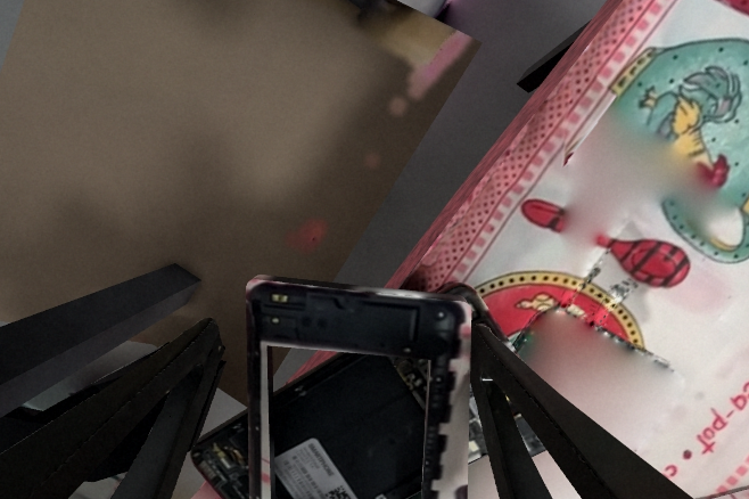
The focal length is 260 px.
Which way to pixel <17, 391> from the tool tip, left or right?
Left.
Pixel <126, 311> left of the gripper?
Yes.
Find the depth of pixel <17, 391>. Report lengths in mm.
Roughly 191 millimetres.
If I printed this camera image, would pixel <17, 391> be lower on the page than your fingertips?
Yes.
